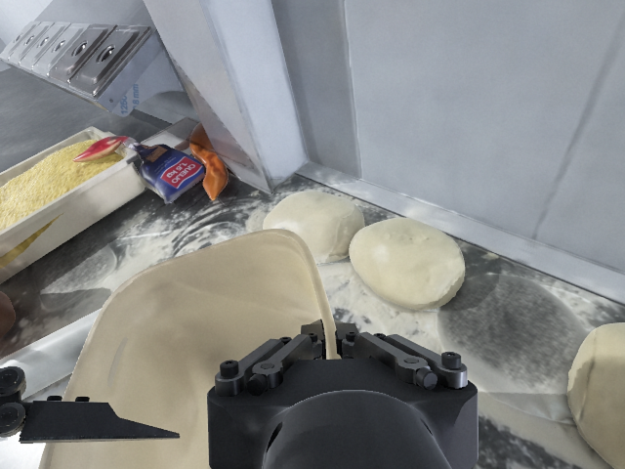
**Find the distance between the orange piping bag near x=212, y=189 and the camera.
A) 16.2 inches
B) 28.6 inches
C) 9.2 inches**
B)

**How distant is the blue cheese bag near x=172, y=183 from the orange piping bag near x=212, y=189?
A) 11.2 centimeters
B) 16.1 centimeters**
A)

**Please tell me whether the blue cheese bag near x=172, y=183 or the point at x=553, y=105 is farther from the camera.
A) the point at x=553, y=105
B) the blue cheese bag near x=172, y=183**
B)

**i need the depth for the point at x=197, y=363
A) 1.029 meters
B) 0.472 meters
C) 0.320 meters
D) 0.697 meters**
C)

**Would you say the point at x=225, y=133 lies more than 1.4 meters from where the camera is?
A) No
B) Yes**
A)

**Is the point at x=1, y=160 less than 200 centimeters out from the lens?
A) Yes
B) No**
A)

